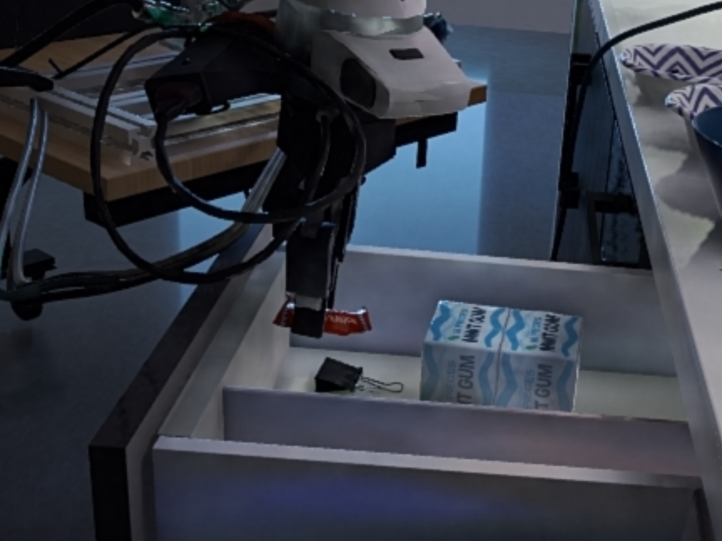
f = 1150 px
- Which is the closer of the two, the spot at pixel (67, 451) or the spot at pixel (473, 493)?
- the spot at pixel (473, 493)
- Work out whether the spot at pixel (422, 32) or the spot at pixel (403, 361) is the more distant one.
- the spot at pixel (403, 361)
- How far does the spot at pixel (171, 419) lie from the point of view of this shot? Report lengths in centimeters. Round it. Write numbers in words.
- sixty-six centimetres
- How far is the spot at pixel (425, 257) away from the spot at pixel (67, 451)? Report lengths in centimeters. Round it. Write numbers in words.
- one hundred thirty-eight centimetres
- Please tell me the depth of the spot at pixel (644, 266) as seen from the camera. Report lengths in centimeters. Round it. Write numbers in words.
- ninety centimetres
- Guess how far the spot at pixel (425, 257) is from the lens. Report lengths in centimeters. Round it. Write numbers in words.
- eighty-eight centimetres
